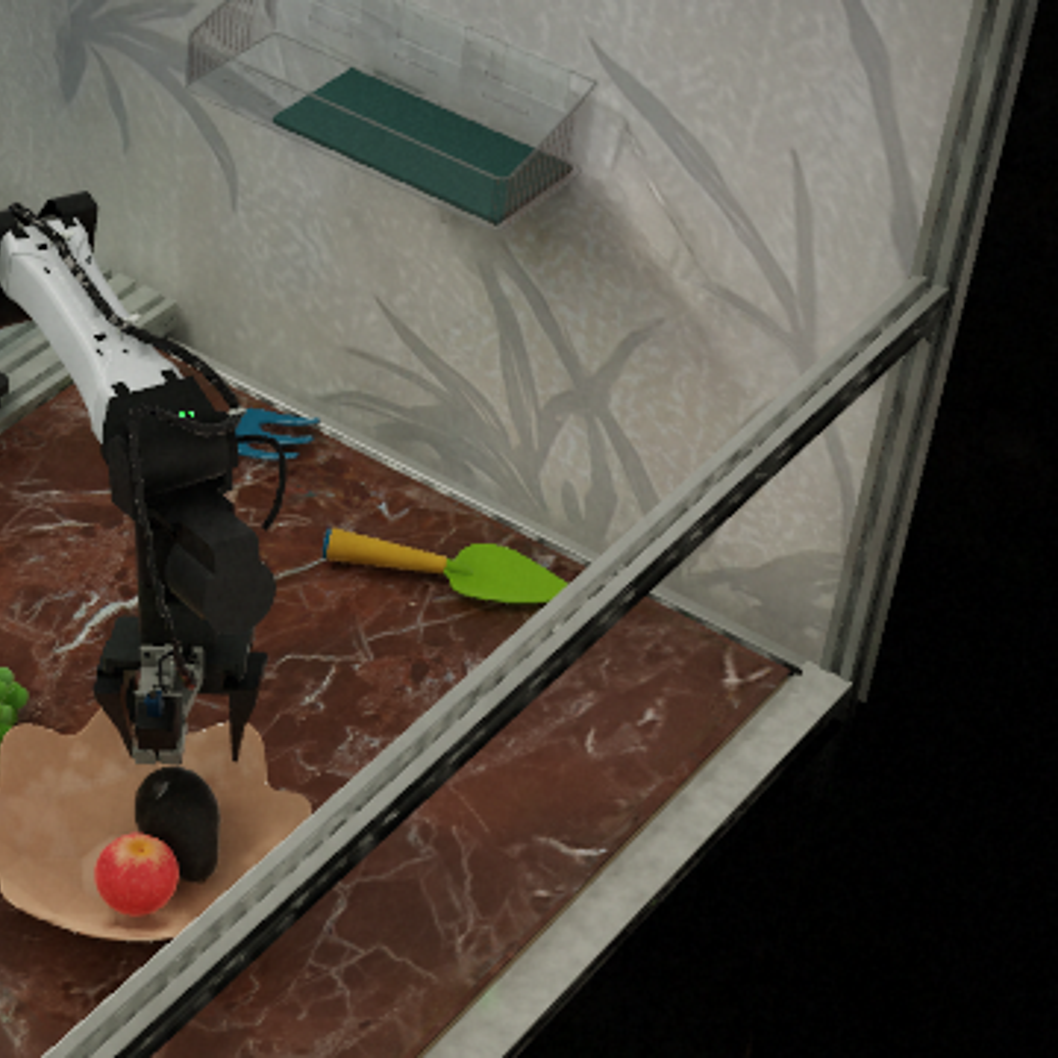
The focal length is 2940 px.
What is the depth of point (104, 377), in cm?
206.4
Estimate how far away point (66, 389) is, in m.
2.650
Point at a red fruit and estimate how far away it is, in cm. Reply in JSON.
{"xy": [124, 889], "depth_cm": 211.1}
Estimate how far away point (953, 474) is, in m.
3.714
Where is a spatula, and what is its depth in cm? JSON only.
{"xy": [501, 565], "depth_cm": 250.1}
